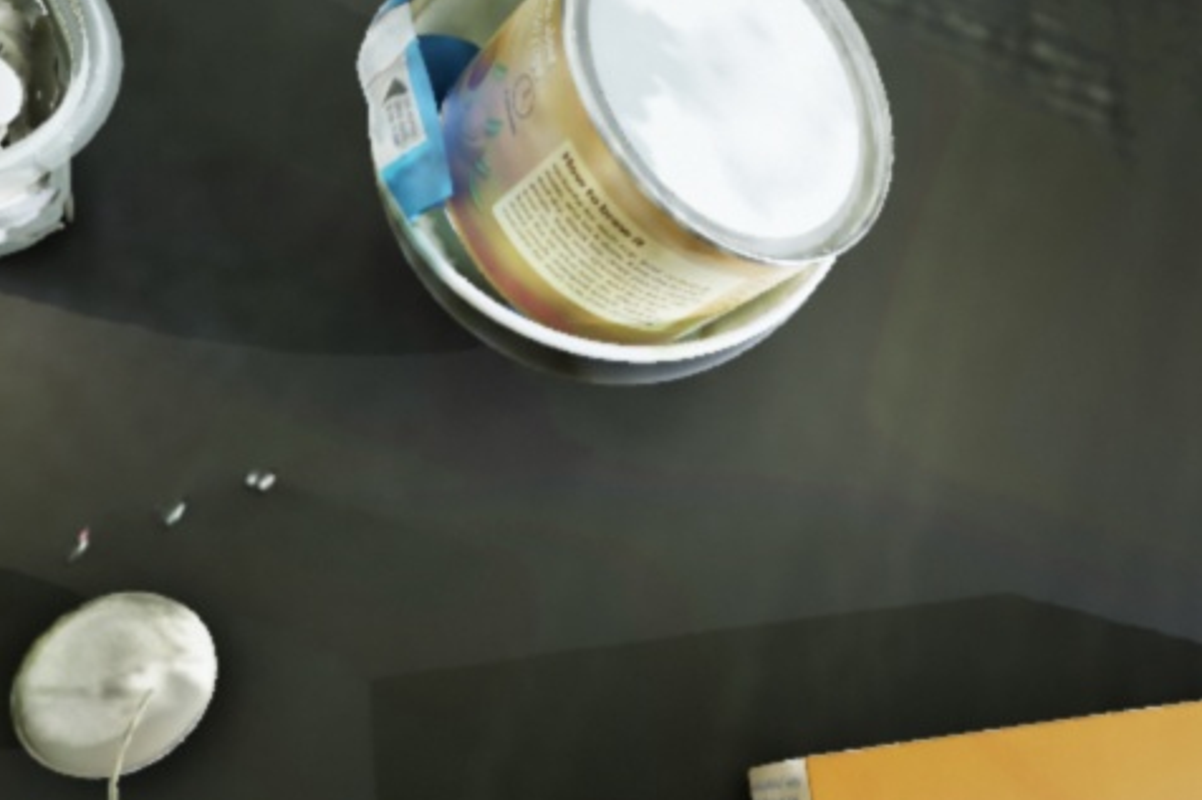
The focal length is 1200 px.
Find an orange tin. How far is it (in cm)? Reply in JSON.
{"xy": [637, 258], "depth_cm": 24.9}
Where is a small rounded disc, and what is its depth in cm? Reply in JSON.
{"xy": [89, 710], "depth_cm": 25.3}
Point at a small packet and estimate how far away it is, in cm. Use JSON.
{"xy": [390, 56], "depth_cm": 24.6}
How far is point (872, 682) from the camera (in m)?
0.32
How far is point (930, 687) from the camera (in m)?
0.33
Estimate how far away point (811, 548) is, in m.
0.33
